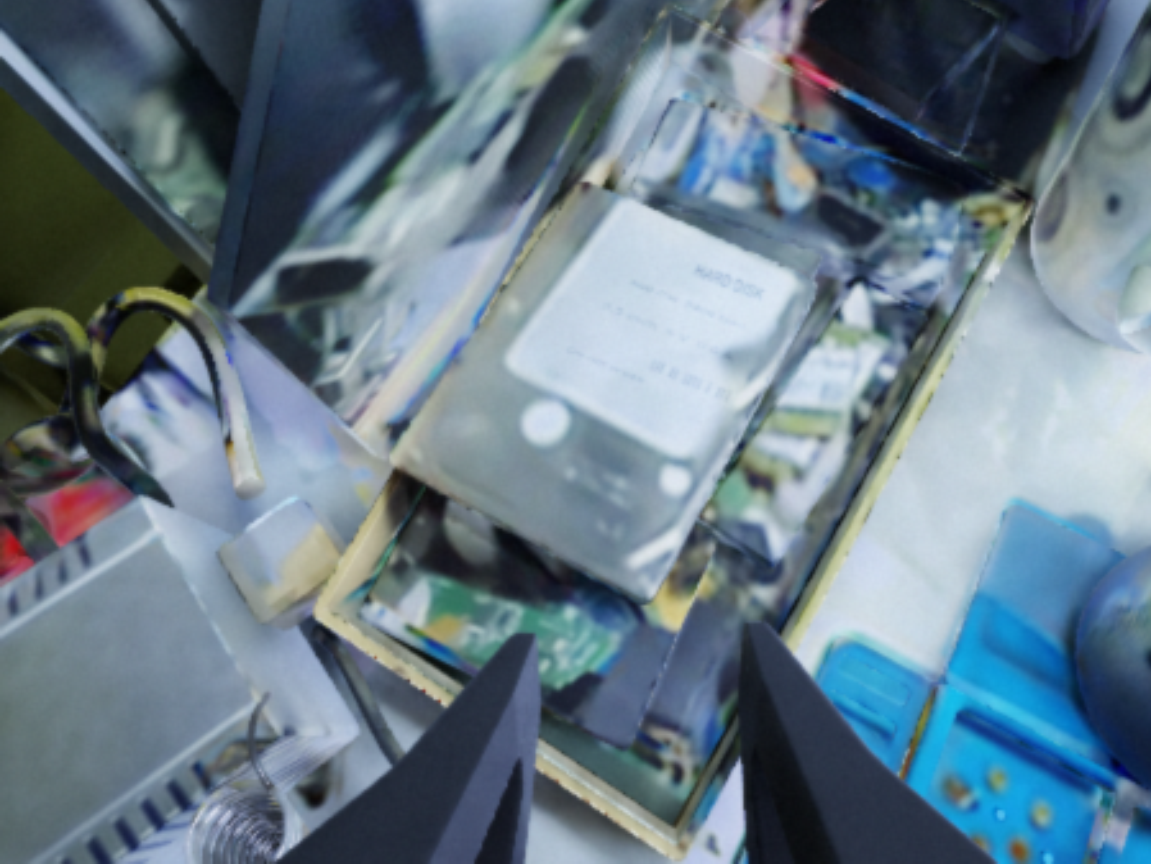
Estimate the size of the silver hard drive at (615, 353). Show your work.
Real size ≈ 8.7 cm
Opposite edges: (517, 535), (686, 224)
Apparent size = √((686 − 517)² + (535 − 224)²) = 354 px
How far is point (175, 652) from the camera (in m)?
0.17
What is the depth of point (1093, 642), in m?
0.20
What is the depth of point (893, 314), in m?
0.23
